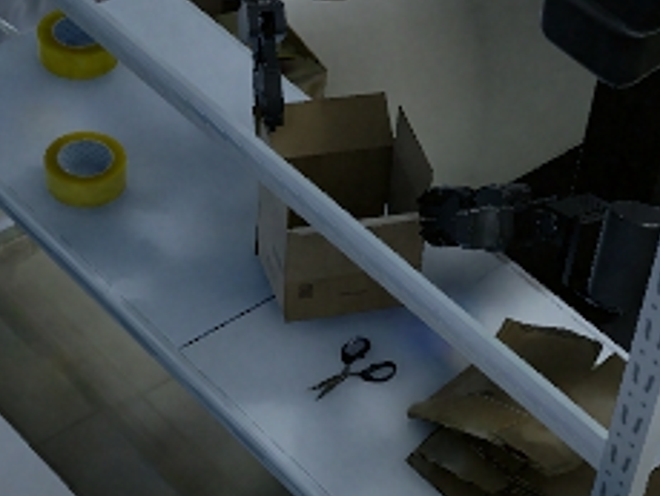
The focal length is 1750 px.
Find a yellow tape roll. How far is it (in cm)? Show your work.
Pixel: (78, 153)
Edges: (43, 170), (126, 170)
Apparent size = 126 − 43 = 83 px
True size ≈ 11.8 cm
Distance = focal length × true size ÷ apparent size = 1750 × 11.8 ÷ 83 = 248.8 cm
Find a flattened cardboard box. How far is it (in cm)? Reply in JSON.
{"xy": [446, 448], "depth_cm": 226.4}
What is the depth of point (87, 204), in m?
2.542
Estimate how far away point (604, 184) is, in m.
2.762
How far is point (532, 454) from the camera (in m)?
2.154
